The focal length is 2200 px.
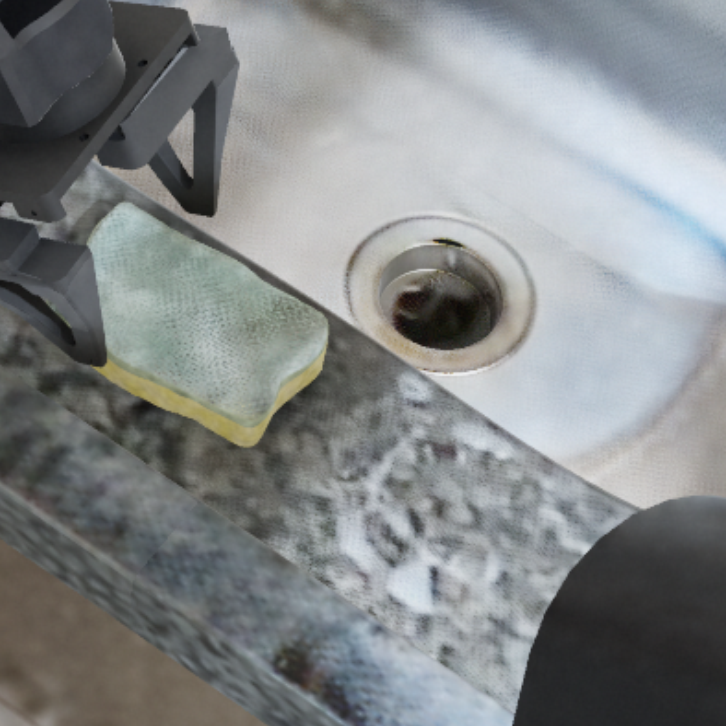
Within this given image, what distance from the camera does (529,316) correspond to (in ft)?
3.670

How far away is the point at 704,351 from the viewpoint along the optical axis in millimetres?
1113

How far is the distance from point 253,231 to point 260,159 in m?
0.044

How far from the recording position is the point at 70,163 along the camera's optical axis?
0.772m

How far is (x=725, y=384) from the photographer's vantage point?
43.48 inches

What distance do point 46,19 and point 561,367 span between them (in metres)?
0.427

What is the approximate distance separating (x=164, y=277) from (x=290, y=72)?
315mm

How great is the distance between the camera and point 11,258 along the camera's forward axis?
784 mm

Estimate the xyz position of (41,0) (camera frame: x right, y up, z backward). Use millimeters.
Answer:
(-110, 124, -756)

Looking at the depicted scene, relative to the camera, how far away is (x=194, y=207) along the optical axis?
89.4cm

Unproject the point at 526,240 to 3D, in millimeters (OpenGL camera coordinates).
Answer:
(83, 63, -1140)

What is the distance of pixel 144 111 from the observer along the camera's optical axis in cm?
80.0

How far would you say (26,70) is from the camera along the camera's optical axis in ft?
2.457

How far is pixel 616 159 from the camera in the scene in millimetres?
1156

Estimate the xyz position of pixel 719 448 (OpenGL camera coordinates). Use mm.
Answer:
(174, -42, -1084)

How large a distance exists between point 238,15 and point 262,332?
0.354 m

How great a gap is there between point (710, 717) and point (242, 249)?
0.692 meters
